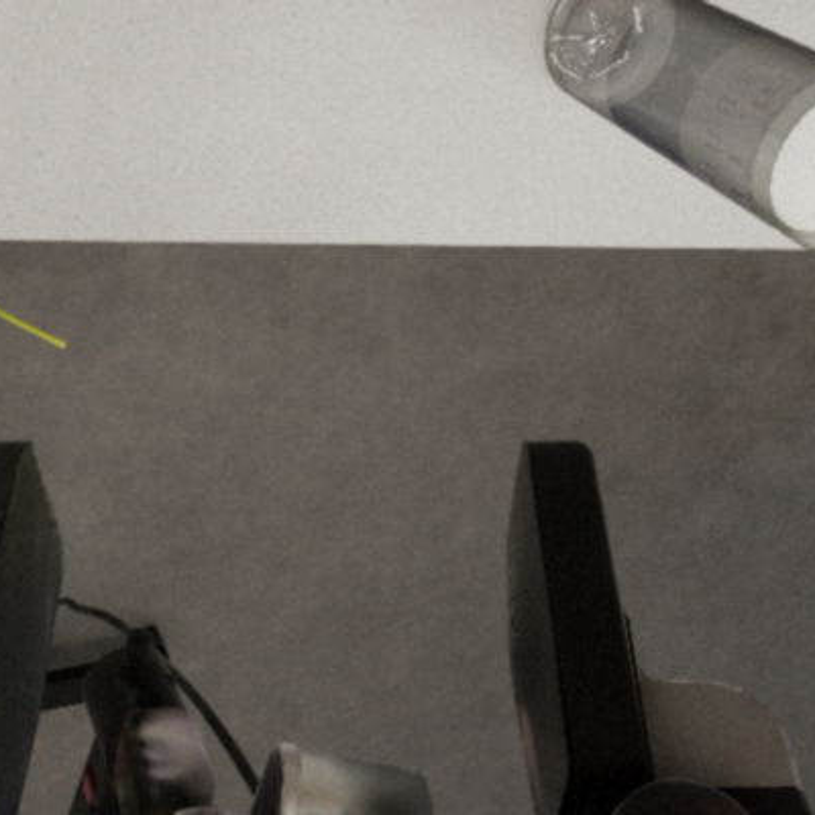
(1) What's the approach distance from the fingertips to the water bottle near 750,104?
Solution: About 34.6cm.
(2) gripper to the water bottle near 750,104: go left or go right?
Solution: Right.
(3) Does point 159,813 appear on the left or right relative to the tool tip?
Solution: Left.
(4) What's the remaining forward stroke to point 90,799?
Solution: About 8.1cm.
(5) How far do the fingertips need to slide left or right to match up with point 90,799?
Solution: Left by 7.4cm.
(6) What lateral offset do the fingertips have to make up to be aligned with point 102,712?
Solution: Left by 7.5cm.
